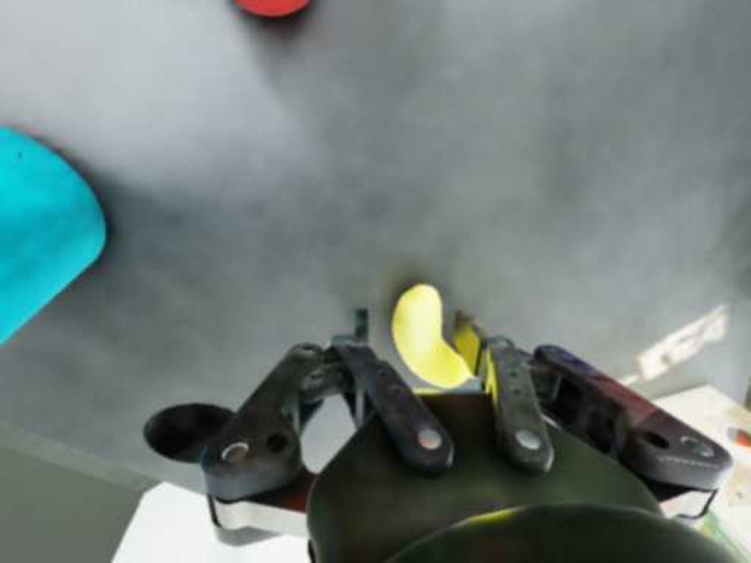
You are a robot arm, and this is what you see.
Prompt: Find how much the surface at (656, 330) is above or below the end effector axis, per the wrist camera. Measure in metres. Tell me briefly.
Response: Roughly 0.035 metres down.

Prompt: Tell me the gap between the fingertips and the surface at (703, 304). Measure in metres. Tell me briefly.
Response: Close to 0.253 metres.

Prompt: How far to the left or right of where the gripper is pointing is the surface at (615, 302) in metres? Tell me briefly.
Response: My estimate is 0.160 metres to the right.

